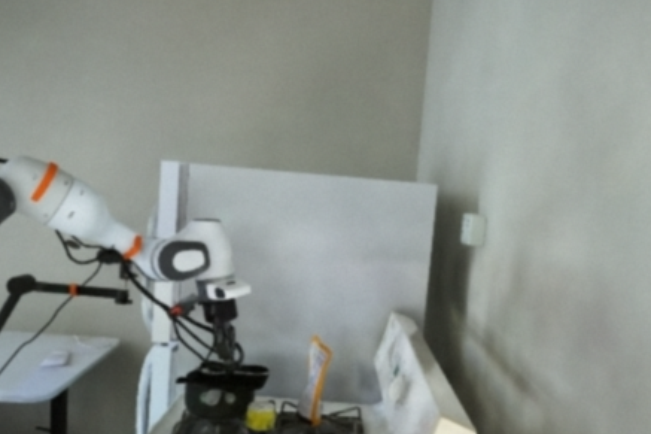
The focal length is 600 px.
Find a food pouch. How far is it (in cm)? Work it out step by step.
Position in the image: (316, 358)
Edge pixels: (306, 423), (322, 344)
Apparent span = sqrt((322 - 306)**2 + (423 - 344)**2) = 81 px
True span ~ 18.6 cm
Depth = focal length * true span / apparent span = 600 * 18.6 / 81 = 137.8 cm
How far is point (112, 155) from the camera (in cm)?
270.5
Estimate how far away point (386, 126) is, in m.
2.774
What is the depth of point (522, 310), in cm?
120.2
